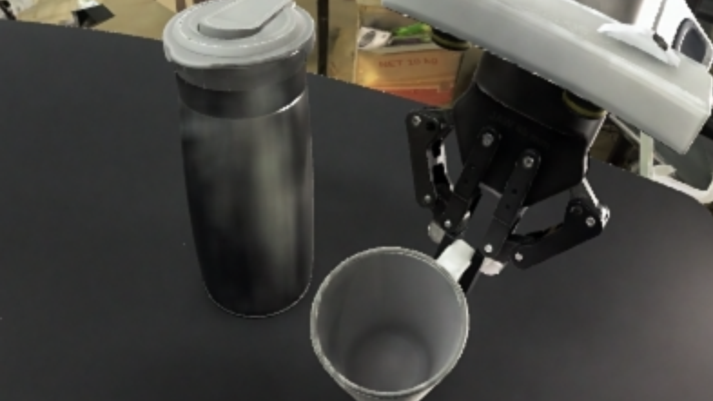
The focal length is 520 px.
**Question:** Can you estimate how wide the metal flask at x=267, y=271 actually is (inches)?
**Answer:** 3

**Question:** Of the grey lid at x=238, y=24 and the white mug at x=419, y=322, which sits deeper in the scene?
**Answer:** white mug

